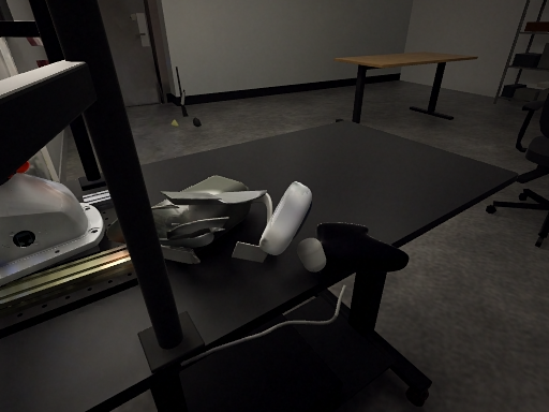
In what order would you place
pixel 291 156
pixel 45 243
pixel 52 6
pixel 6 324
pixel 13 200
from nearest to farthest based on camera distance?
pixel 52 6 → pixel 6 324 → pixel 13 200 → pixel 45 243 → pixel 291 156

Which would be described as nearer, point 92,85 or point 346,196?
point 92,85

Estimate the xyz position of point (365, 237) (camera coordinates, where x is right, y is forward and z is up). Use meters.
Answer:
(0.132, 0.468, -0.046)

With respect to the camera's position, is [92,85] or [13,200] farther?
[13,200]

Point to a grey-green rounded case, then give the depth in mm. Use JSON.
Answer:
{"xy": [178, 226], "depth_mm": 397}

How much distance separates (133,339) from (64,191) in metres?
0.248

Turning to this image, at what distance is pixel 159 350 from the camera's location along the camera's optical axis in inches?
13.85

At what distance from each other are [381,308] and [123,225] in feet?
4.556

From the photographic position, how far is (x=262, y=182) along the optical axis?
0.725 m

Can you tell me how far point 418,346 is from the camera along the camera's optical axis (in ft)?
4.179

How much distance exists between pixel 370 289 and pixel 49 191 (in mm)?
947

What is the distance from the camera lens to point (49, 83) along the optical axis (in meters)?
0.147

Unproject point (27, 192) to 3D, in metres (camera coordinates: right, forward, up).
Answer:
(-0.322, 0.420, 0.017)

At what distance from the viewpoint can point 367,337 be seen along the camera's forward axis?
1.194 m

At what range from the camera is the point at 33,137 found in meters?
0.127

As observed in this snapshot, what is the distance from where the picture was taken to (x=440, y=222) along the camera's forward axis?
0.604m

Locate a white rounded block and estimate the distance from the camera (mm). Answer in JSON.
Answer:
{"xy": [282, 220], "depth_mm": 399}

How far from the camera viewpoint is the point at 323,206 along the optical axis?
0.632m

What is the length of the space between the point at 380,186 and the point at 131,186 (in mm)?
572
